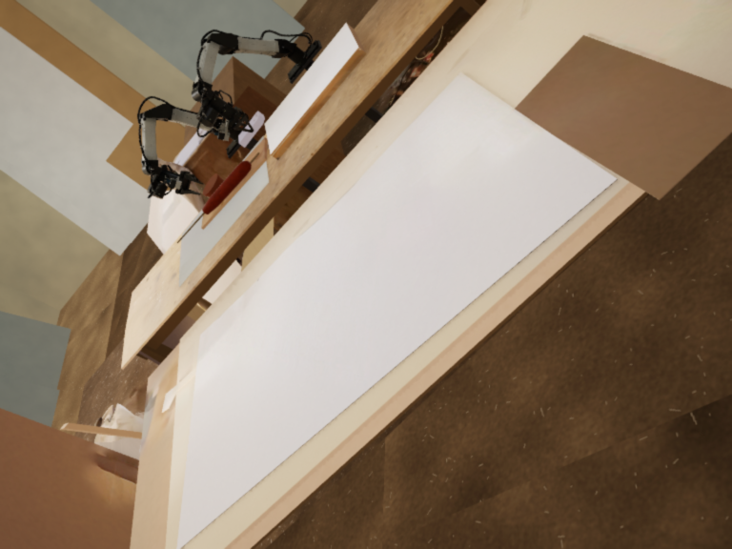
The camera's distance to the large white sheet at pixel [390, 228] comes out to 8.0 feet.
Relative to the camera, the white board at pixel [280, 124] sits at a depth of 10.7 feet.
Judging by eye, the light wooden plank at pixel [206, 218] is 11.5 feet from the camera.
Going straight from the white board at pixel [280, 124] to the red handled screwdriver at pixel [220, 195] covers 1.3 feet.
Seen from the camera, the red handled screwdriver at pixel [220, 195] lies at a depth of 11.1 feet.
